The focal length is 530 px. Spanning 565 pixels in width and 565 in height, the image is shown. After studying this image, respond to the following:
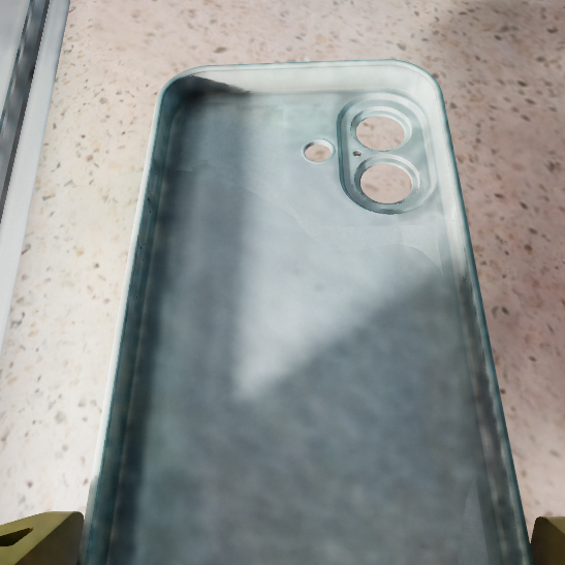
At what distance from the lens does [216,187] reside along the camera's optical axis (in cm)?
13.5

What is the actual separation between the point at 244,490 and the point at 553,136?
160 millimetres

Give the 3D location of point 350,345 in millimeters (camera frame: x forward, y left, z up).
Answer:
(111, -15, -13)

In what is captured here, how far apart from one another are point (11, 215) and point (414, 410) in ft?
0.518

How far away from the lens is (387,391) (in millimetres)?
106

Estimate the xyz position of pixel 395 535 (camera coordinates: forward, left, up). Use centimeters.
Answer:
(9.3, -2.0, -4.6)

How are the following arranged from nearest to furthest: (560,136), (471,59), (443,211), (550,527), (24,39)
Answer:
(550,527)
(443,211)
(560,136)
(471,59)
(24,39)

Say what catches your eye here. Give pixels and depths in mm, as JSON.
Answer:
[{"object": "light blue phone case", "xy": [376, 545], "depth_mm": 92}]

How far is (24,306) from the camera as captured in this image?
17.3 cm

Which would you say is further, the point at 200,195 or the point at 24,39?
the point at 24,39

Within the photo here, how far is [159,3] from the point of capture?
24.1 cm

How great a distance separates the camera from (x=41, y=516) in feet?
0.282

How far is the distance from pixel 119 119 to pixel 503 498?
0.186m

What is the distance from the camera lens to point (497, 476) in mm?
95

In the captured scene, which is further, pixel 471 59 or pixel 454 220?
pixel 471 59

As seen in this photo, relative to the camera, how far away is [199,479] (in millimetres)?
99

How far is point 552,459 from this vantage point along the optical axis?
0.133m
